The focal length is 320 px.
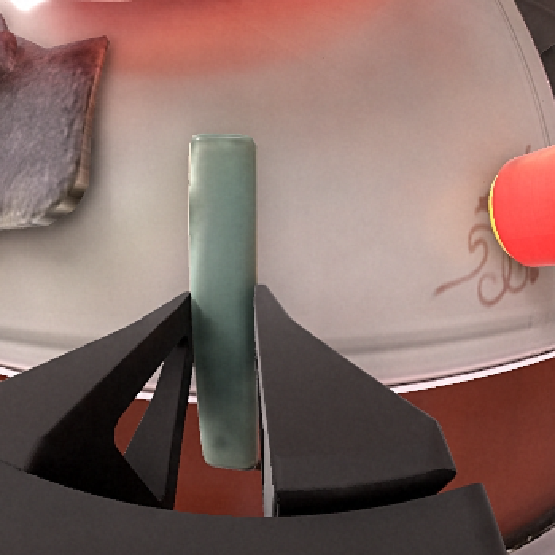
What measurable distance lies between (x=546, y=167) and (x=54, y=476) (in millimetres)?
185

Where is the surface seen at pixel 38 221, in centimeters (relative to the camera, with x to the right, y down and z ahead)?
(-12.1, -2.6, 13.0)

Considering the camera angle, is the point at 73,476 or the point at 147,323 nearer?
the point at 73,476

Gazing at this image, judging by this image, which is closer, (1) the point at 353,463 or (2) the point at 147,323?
(1) the point at 353,463

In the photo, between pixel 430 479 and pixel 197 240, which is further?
pixel 197 240

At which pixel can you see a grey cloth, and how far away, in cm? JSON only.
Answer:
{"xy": [23, 110], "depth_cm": 12.5}

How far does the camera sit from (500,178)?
140 mm

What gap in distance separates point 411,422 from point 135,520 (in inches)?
1.18

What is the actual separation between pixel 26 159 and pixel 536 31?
623 mm

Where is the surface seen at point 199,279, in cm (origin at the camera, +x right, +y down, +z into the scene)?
(-2.3, 0.1, 9.5)

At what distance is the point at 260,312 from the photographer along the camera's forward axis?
0.231 ft

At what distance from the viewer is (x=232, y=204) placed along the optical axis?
0.094 meters

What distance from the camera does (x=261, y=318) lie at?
0.217 feet

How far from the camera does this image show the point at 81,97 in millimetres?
133

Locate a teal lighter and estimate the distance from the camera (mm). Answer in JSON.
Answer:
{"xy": [228, 234], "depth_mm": 94}

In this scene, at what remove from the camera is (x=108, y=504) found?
2.3 centimetres

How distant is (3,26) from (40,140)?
14.1cm

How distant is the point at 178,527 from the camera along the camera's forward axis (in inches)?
0.90

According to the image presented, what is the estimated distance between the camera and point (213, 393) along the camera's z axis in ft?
0.320
